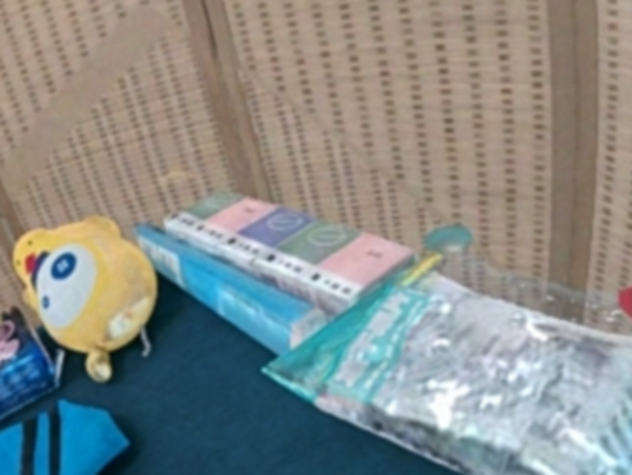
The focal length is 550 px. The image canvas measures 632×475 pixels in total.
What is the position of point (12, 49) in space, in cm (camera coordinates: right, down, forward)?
(-50.1, -34.0, 79.7)

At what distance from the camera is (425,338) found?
251 mm

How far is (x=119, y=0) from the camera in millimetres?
760

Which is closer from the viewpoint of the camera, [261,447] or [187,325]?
[261,447]

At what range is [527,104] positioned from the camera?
25.49 inches

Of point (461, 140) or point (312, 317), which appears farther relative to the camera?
point (461, 140)

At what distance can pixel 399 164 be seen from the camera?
772 millimetres

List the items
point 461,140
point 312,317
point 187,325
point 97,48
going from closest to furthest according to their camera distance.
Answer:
point 312,317 < point 187,325 < point 461,140 < point 97,48

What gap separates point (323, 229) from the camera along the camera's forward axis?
446 mm

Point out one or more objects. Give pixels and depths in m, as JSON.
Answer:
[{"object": "yellow plush toy", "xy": [82, 279], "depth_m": 0.401}, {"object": "light blue flat box", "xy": [278, 327], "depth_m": 0.372}]

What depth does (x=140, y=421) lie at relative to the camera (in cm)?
36.1

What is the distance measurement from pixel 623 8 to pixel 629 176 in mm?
203

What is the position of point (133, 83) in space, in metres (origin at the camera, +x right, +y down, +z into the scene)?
(-0.288, -0.255, 0.826)

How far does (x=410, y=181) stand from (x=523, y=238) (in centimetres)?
18.0

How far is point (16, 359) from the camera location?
1.291 ft

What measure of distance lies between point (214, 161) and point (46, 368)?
533mm

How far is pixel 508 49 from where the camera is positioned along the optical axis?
0.62 m

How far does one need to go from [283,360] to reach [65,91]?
29.55 inches
